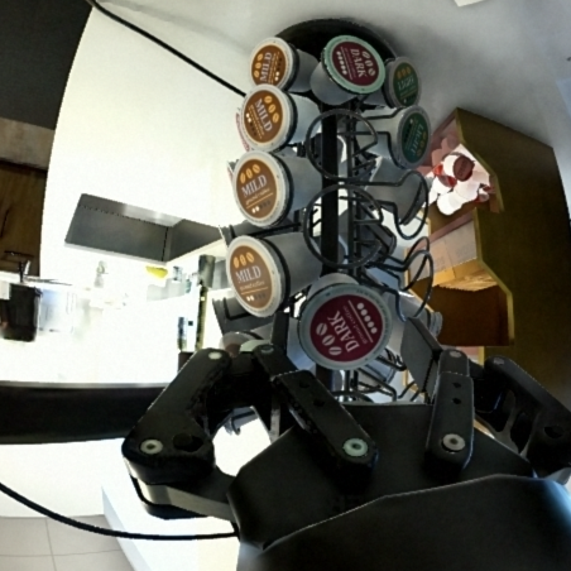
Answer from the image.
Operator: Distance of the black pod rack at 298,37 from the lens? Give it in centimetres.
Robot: about 23.6 centimetres
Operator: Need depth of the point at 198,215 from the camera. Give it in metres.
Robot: about 0.723 metres
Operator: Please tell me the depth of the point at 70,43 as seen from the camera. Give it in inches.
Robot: about 37.7 inches
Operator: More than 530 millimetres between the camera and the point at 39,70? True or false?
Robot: true
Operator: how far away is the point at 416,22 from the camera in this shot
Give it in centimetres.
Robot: about 21.7 centimetres
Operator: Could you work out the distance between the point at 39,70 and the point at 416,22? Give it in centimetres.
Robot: about 170.8 centimetres
